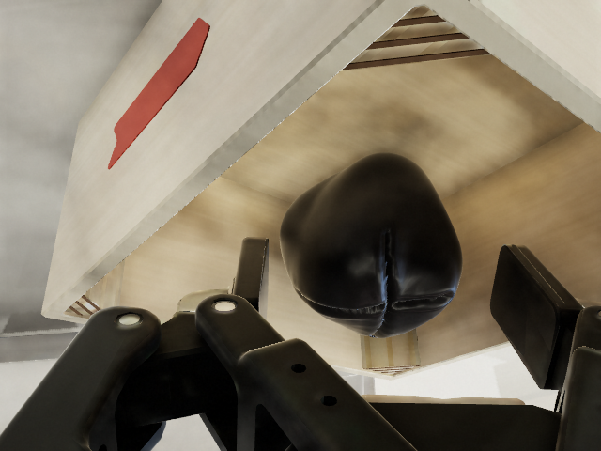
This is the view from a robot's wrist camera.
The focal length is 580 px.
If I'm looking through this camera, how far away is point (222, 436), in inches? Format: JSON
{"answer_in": 4.5}
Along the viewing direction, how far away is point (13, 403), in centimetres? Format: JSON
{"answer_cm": 26.0}
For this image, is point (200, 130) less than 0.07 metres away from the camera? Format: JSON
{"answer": false}
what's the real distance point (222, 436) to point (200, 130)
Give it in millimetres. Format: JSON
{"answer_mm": 61}
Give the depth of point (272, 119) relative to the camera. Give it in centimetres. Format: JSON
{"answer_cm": 8.3}
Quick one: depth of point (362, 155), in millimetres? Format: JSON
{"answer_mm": 195}
